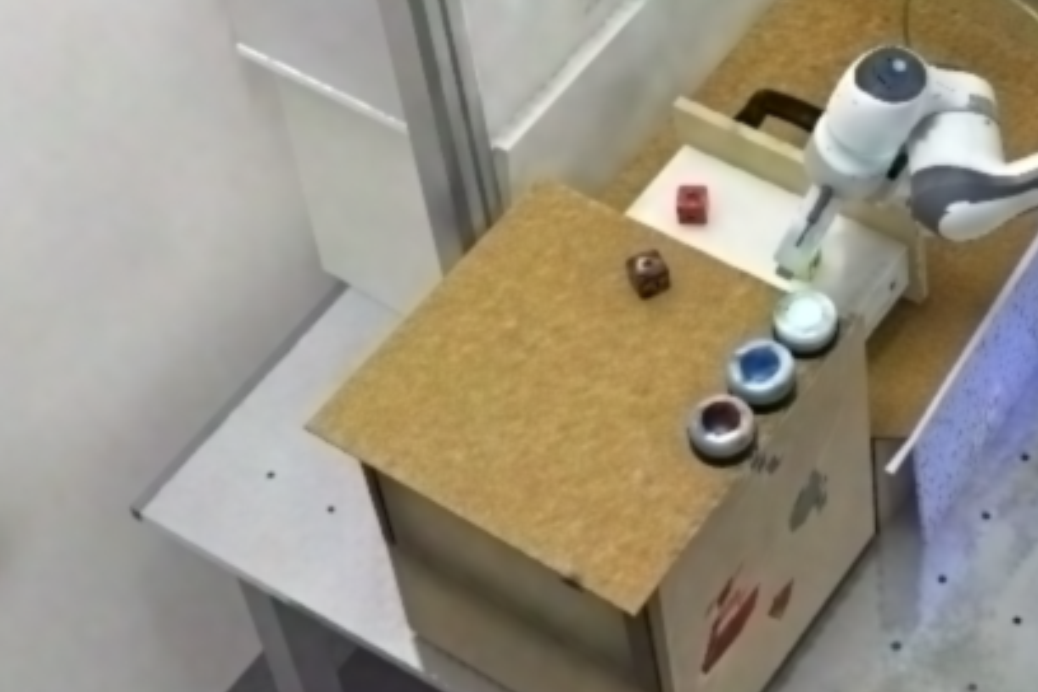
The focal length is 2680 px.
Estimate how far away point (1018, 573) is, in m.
3.03
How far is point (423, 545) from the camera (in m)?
2.88
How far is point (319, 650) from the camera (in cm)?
351.0
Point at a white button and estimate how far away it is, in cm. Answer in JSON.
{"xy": [792, 316], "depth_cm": 274.5}
